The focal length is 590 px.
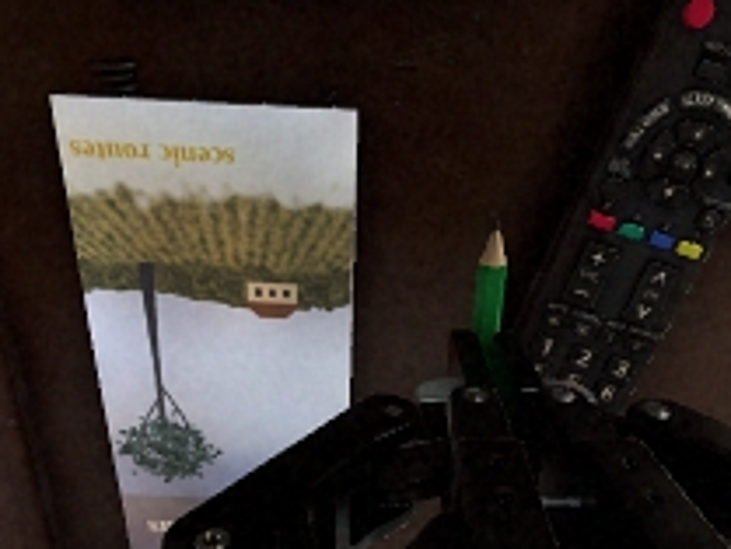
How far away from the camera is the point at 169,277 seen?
21.8 cm

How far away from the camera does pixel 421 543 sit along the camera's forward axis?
0.086 metres

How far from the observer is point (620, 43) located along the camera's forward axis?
0.677 feet

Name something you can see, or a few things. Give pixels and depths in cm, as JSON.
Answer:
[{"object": "black remote", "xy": [666, 218], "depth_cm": 19.7}, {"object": "green writing utensil", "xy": [498, 274], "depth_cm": 15.7}]

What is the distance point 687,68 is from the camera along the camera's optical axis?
185mm

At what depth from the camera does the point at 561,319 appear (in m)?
0.207

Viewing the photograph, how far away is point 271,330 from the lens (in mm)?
223

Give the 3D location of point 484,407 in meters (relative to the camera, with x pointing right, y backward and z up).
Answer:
(0.025, -0.120, -0.029)

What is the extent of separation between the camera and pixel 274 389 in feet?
0.756

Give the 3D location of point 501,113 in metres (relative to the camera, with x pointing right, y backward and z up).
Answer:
(0.047, -0.213, 0.051)

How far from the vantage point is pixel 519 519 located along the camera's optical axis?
0.268ft
